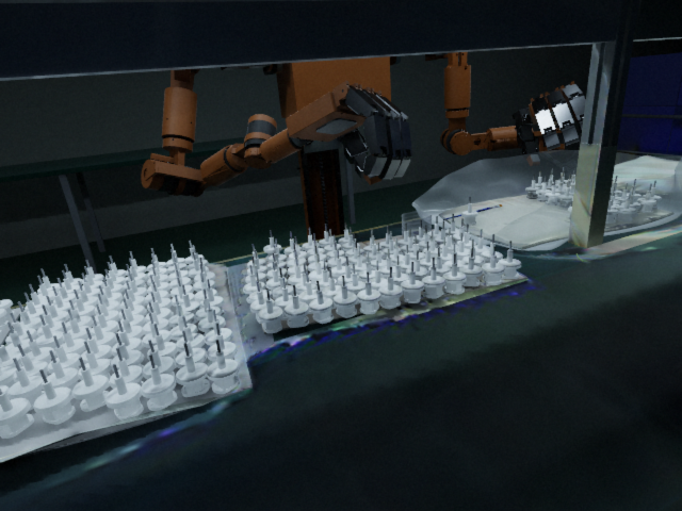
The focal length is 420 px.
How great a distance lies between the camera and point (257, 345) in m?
0.574

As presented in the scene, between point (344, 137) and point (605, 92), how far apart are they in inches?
18.29

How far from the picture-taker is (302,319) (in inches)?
23.56

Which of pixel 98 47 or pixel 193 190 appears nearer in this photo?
pixel 98 47

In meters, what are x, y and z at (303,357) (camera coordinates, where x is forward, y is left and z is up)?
(0.542, 0.048, -0.130)

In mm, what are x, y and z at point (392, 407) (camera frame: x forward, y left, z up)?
(445, -54, -159)

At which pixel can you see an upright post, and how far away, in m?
(588, 220), 0.774 m

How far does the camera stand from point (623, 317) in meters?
0.566

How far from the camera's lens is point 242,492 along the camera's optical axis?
364 mm

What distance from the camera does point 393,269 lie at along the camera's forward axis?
699 millimetres

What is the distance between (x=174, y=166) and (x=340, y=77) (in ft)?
1.676

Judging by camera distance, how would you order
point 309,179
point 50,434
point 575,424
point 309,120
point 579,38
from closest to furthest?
1. point 575,424
2. point 50,434
3. point 579,38
4. point 309,120
5. point 309,179

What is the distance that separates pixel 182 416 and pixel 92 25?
1.312ft

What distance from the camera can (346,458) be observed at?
38.8 centimetres

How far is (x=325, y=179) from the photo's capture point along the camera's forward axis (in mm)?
1555

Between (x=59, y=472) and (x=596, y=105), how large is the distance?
900 mm

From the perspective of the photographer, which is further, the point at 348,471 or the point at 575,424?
the point at 575,424

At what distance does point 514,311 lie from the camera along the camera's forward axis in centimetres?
60.4
